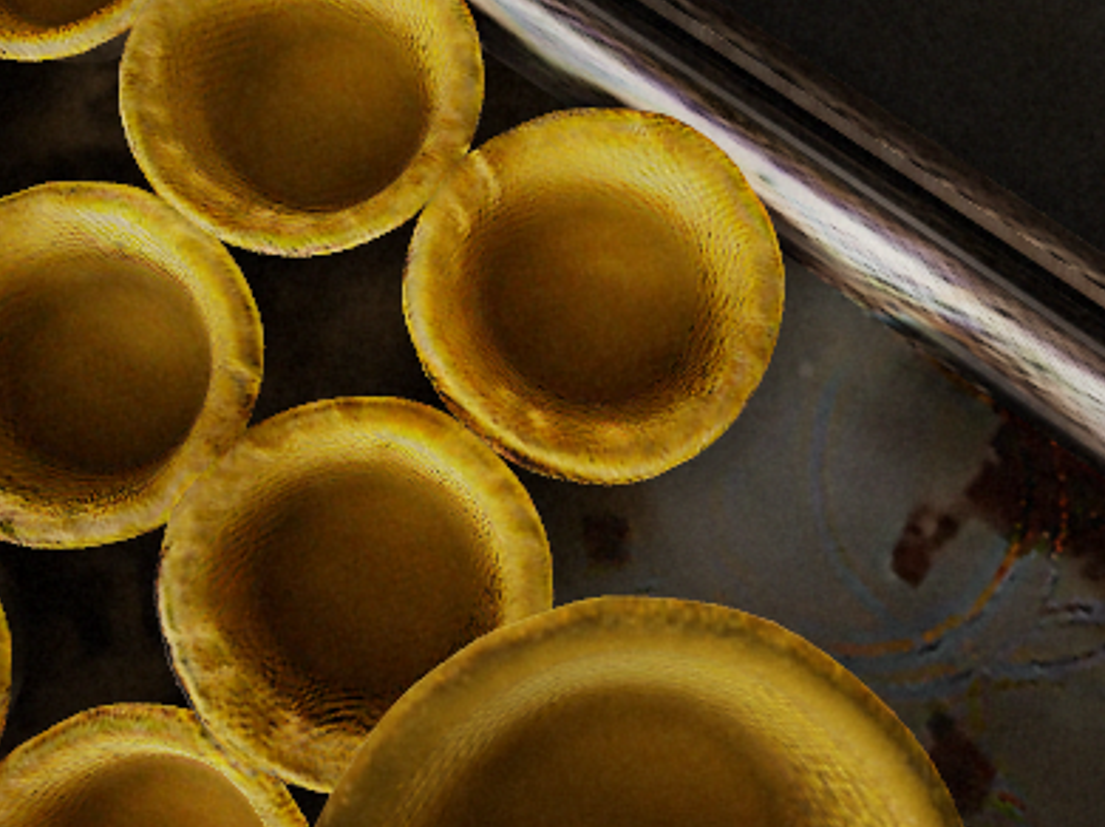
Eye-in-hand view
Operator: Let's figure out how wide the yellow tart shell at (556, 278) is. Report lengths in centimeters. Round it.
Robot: 6 centimetres
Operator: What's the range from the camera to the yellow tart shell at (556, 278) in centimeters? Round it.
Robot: 16 centimetres
